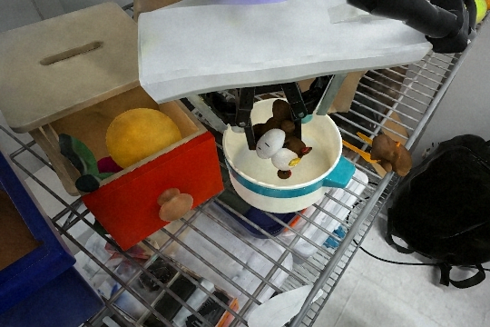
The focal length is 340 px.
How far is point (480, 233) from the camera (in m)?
0.931
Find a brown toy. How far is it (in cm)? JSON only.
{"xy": [273, 133], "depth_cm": 31.6}
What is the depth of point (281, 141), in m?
0.312
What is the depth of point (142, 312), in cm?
64.3
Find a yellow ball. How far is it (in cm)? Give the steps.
Position in the image: (141, 125)
Endpoints: (107, 149), (169, 118)
Size in pixels = sqrt((169 - 107)^2 + (149 - 118)^2) = 69 px
Physical size ≈ 5.8 cm
Depth = focal length * physical size / size in pixels = 340 * 5.8 / 69 = 28.6 cm
